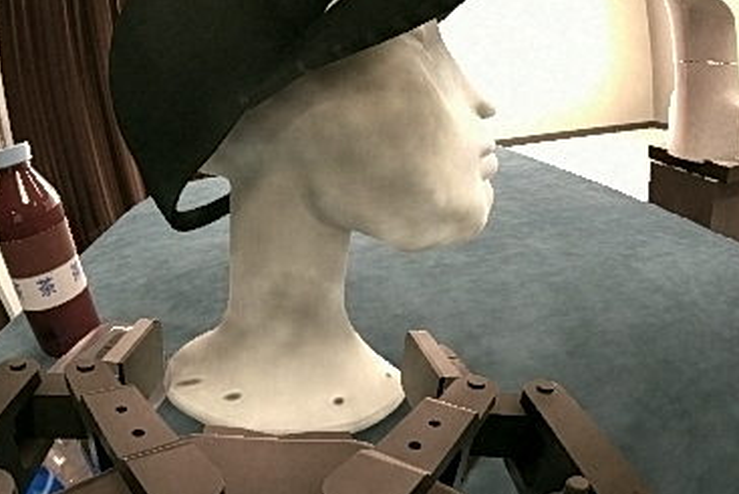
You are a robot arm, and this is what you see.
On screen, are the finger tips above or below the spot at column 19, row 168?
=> Below.
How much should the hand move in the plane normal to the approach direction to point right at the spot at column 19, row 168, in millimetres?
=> 192 to the left, 66 up
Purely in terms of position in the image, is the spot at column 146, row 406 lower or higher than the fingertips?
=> Lower.
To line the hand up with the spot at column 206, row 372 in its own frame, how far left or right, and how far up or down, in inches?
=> 1.8 to the left, 2.0 down
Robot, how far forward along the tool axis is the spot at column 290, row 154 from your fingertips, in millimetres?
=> 34
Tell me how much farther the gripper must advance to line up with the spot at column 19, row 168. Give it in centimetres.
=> 12.2
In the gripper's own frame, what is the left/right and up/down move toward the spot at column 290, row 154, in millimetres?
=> 3 to the right, 69 up
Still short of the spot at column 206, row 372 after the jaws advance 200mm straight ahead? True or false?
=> False.
